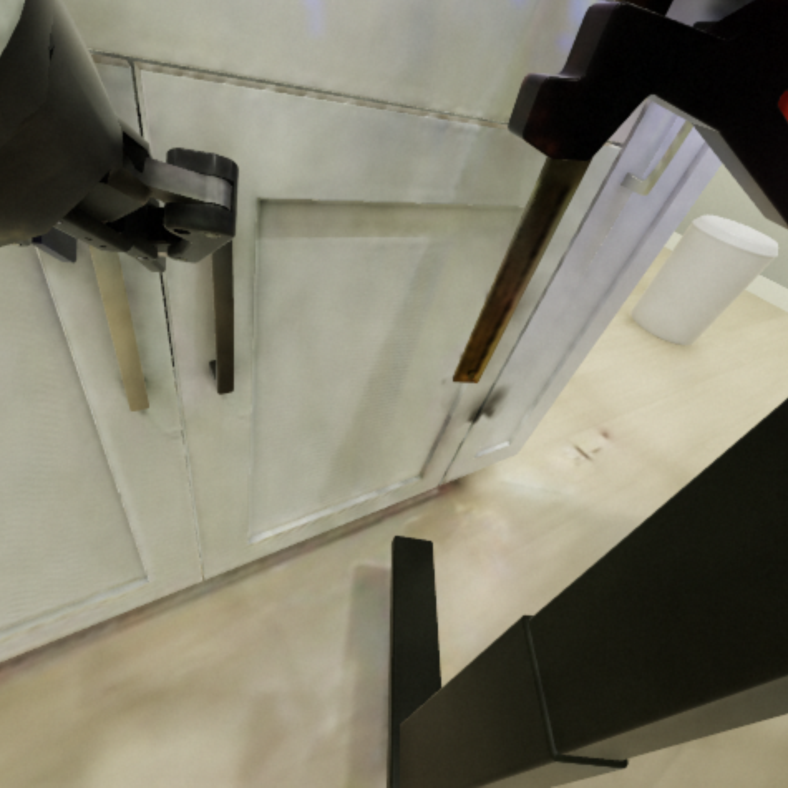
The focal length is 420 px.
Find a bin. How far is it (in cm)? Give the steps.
Location: (666, 304)
Endpoints: (672, 252), (730, 305)
Size in pixels = √((730 - 672)² + (305 - 252)²) = 79 px
Actual size ≈ 29.3 cm
Distance from the camera = focal length × actual size / size in pixels = 420 × 29.3 / 79 = 155.8 cm
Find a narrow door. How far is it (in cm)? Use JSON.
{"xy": [656, 206], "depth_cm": 52.6}
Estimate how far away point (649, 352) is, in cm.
163.0
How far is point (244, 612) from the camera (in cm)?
66.0
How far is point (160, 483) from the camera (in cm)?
40.4
